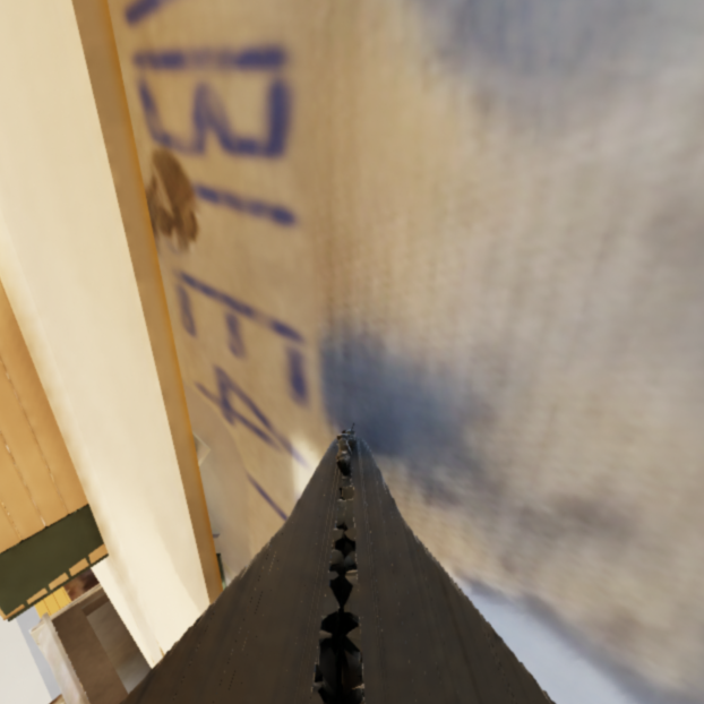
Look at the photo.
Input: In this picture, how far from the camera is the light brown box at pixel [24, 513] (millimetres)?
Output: approx. 202 mm
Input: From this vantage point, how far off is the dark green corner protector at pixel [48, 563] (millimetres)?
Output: approx. 221 mm
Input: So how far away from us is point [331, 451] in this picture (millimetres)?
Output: approx. 86 mm
